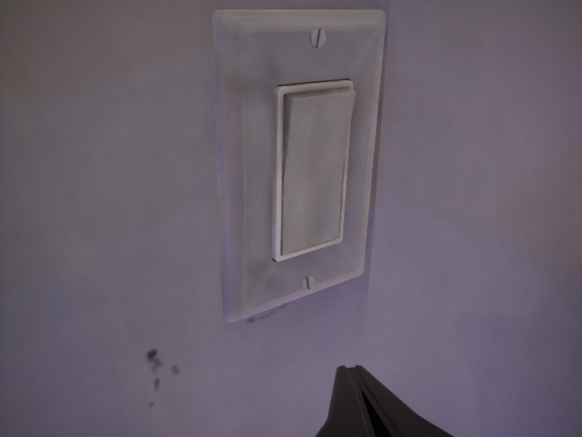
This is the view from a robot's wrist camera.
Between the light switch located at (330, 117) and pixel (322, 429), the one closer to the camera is pixel (322, 429).
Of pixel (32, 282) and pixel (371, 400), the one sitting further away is pixel (32, 282).
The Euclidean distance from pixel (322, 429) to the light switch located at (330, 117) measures 126 millimeters.
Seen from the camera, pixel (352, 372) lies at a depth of 117 millimeters.
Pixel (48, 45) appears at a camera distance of 138 millimeters.
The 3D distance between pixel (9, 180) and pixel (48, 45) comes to 38 millimeters.
